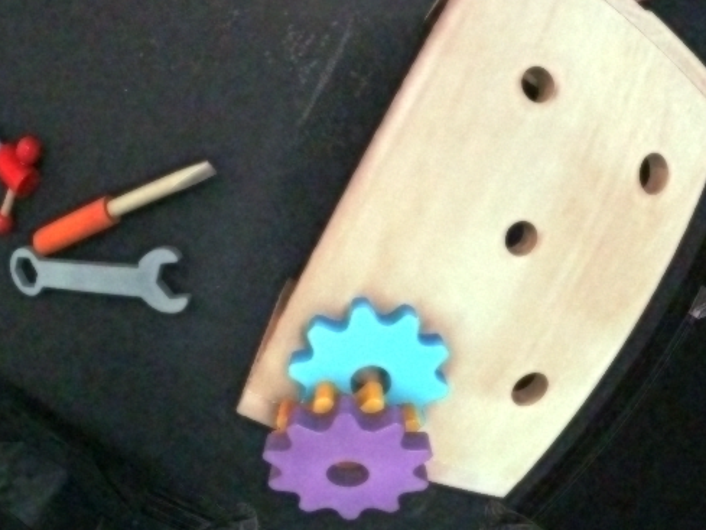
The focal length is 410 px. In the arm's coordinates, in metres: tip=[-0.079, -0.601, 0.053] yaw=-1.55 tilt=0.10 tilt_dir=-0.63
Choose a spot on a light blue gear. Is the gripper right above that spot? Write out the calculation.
Light blue gear: at (327, 358)
Spot straight below the gripper: (366, 476)
Gap right in the image ≈ -0.011 m
Gap up in the image ≈ 0.036 m
Image right, in the arm's axes = (cos(yaw), sin(yaw)) = (cos(-1.55), sin(-1.55)) = (0.021, -1.000)
Image up, in the arm's axes = (-sin(yaw), cos(yaw)) = (1.000, 0.021)
Move = gap right × image right + gap up × image up = -0.011 × (0.021, -1.000) + 0.036 × (1.000, 0.021) = (0.036, 0.012) m
Goal = tip + move = (-0.079, -0.601) + (0.036, 0.012) = (-0.043, -0.589) m
Length of the move = √(0.036² + 0.012²) = 0.038 m
Lined up (within 0.02 m)? 0.038 ≥ 0.02, so no
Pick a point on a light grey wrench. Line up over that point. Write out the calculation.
Light grey wrench: at (49, 273)
Spot straight below the gripper: (366, 476)
Gap right in the image ≈ -0.225 m
Gap up in the image ≈ 0.019 m
Image right, in the arm's axes = (cos(yaw), sin(yaw)) = (cos(-1.55), sin(-1.55)) = (0.021, -1.000)
Image up, in the arm's axes = (-sin(yaw), cos(yaw)) = (1.000, 0.021)
Move = gap right × image right + gap up × image up = -0.225 × (0.021, -1.000) + 0.019 × (1.000, 0.021) = (0.014, 0.225) m
Goal = tip + move = (-0.079, -0.601) + (0.014, 0.225) = (-0.065, -0.376) m
Length of the move = √(0.014² + 0.225²) = 0.225 m
Lined up before moving (within 0.02 m)? 0.225 ≥ 0.02, so no
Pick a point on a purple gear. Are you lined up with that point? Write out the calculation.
Purple gear: at (302, 448)
Spot straight below the gripper: (366, 476)
Gap right in the image ≈ -0.019 m
Gap up in the image ≈ 0.015 m
Image right, in the arm's axes = (cos(yaw), sin(yaw)) = (cos(-1.55), sin(-1.55)) = (0.021, -1.000)
Image up, in the arm's axes = (-sin(yaw), cos(yaw)) = (1.000, 0.021)
Move = gap right × image right + gap up × image up = -0.019 × (0.021, -1.000) + 0.015 × (1.000, 0.021) = (0.015, 0.019) m
Goal = tip + move = (-0.079, -0.601) + (0.015, 0.019) = (-0.064, -0.582) m
Length of the move = √(0.015² + 0.019²) = 0.024 m
Lined up (within 0.02 m)? 0.024 ≥ 0.02, so no
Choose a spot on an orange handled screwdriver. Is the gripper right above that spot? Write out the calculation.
Orange handled screwdriver: at (58, 230)
Spot straight below the gripper: (366, 476)
Gap right in the image ≈ -0.201 m
Gap up in the image ≈ 0.053 m
Image right, in the arm's axes = (cos(yaw), sin(yaw)) = (cos(-1.55), sin(-1.55)) = (0.021, -1.000)
Image up, in the arm's axes = (-sin(yaw), cos(yaw)) = (1.000, 0.021)
Move = gap right × image right + gap up × image up = -0.201 × (0.021, -1.000) + 0.053 × (1.000, 0.021) = (0.049, 0.202) m
Goal = tip + move = (-0.079, -0.601) + (0.049, 0.202) = (-0.030, -0.399) m
Length of the move = √(0.049² + 0.202²) = 0.208 m
Lined up (within 0.02 m)? 0.208 ≥ 0.02, so no
